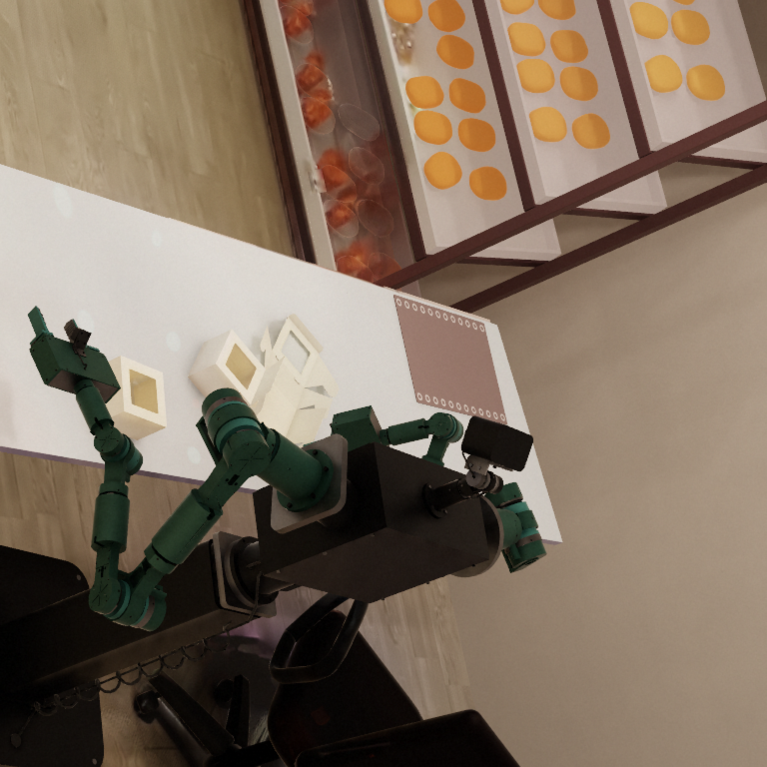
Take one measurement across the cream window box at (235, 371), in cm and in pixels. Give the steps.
True size ≈ 14.5 cm
Edges: (197, 353), (259, 382)
Apparent size = √((259 - 197)² + (382 - 353)²) = 68 px
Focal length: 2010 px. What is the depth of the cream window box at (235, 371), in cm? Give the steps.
Distance = focal length · true size / apparent size = 2010 · 14.5 / 68 = 428.6 cm
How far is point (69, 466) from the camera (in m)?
5.100
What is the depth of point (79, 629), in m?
3.970
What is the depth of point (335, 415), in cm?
429.7
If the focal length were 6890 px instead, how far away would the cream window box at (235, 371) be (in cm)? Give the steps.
Distance = focal length · true size / apparent size = 6890 · 14.5 / 68 = 1469.2 cm
